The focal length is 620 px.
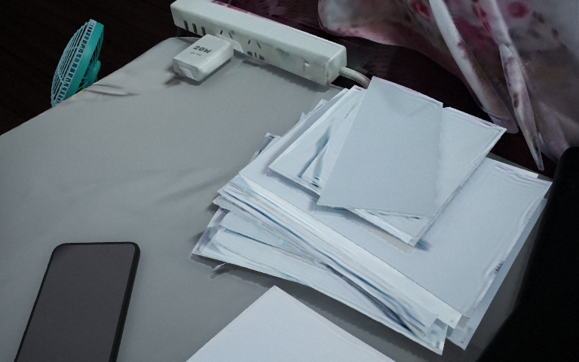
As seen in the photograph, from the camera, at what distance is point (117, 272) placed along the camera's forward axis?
1.563 ft

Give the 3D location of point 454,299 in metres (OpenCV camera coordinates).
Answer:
(0.115, 0.082, 0.433)

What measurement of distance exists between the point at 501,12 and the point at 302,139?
0.191 m

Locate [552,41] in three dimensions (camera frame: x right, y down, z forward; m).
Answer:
(0.210, -0.111, 0.500)

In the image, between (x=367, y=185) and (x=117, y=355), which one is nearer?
(x=117, y=355)

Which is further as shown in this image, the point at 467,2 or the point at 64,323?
the point at 467,2

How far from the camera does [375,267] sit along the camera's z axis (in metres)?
0.454

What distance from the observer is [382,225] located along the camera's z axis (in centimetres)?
46.5

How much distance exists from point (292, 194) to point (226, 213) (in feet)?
0.188

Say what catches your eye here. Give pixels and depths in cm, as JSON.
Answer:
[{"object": "teal electric fan", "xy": [90, 73], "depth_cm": 80.6}, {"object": "black phone", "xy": [97, 275], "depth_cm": 47.5}, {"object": "white power strip", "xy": [283, 47], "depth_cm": 63.6}]

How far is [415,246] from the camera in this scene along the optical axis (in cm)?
46.1

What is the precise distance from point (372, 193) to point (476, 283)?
0.102 meters

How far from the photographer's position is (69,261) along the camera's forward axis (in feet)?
1.596

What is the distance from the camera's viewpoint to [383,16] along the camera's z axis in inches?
25.84

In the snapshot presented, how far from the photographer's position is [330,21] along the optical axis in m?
0.675

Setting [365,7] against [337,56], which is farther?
[365,7]

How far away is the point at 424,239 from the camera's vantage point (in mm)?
464

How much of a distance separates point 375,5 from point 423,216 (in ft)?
0.929
